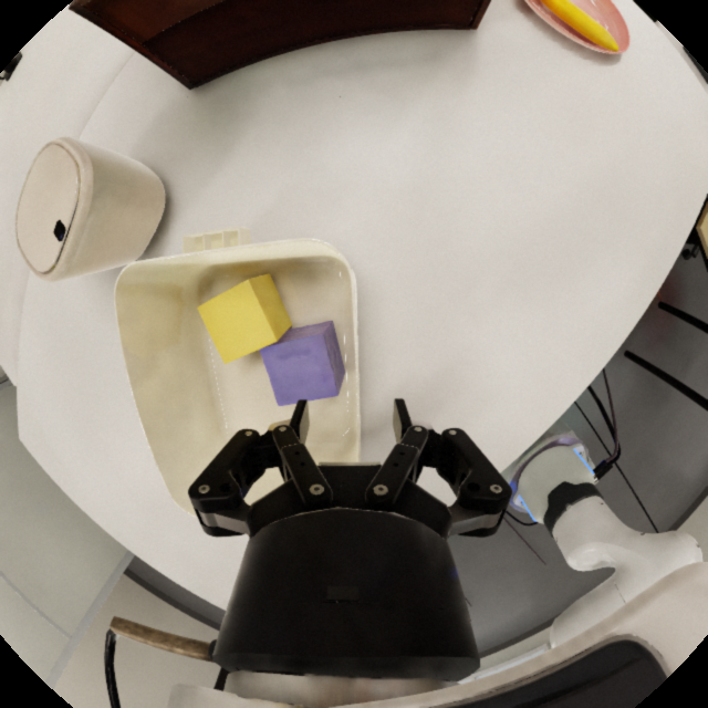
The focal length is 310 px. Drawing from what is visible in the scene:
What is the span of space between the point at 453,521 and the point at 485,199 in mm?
296

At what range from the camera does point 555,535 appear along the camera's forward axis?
387mm

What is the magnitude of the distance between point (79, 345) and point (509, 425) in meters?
0.638

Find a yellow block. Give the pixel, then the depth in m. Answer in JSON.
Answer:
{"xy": [251, 328], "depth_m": 0.263}

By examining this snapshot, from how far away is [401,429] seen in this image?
175 millimetres

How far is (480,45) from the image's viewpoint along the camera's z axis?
210 millimetres

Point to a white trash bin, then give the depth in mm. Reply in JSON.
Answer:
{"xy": [75, 185], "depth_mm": 156}

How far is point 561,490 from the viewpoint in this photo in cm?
42.1

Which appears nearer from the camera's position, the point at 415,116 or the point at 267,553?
the point at 267,553

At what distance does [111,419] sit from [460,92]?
26.02 inches

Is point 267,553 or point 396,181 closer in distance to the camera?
point 267,553

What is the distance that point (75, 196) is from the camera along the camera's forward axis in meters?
0.160

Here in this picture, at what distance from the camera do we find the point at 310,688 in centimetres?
3.4

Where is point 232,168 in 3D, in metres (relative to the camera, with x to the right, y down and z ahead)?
(-0.131, -0.200, 0.277)

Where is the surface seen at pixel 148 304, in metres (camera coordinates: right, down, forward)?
(-0.181, -0.043, 0.231)

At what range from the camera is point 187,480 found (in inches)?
10.94

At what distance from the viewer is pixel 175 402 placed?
0.273 meters

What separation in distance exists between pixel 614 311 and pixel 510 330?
162mm

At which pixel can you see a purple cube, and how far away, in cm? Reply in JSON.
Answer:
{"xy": [313, 368], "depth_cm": 27.4}

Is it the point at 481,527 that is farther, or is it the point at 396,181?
the point at 396,181
